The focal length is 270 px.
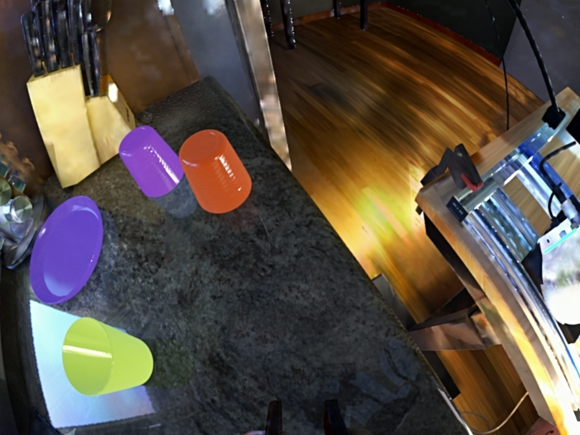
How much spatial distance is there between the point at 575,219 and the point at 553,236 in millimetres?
52

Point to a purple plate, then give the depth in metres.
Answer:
[66,271], 0.315 metres

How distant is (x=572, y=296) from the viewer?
8.63 inches

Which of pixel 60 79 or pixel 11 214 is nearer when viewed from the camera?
pixel 60 79

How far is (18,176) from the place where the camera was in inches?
13.72

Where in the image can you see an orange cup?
(215, 160)

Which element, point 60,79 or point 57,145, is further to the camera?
point 57,145

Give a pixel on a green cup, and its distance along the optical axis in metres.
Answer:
[102,359], 0.225 metres

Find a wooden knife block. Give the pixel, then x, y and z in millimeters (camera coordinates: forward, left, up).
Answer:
(62, 98), at (280, 344, 182)

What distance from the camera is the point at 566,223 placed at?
1.011ft

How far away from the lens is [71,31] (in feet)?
0.746

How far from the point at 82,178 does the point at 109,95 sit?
170mm

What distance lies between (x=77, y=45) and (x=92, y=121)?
134 mm

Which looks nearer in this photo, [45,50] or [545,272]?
[45,50]

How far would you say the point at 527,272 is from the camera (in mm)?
307

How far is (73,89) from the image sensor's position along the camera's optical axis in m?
0.283

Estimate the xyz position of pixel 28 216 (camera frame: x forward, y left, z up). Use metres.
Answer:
(0.326, 0.468, 0.005)

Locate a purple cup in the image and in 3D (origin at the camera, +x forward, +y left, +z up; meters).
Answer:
(149, 157), at (0.308, 0.179, 0.078)

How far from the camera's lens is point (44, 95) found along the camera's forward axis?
25.6cm

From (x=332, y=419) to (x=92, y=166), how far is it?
519mm

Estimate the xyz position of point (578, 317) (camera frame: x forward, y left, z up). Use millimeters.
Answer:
(220, -434, -147)

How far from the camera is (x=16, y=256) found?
325mm
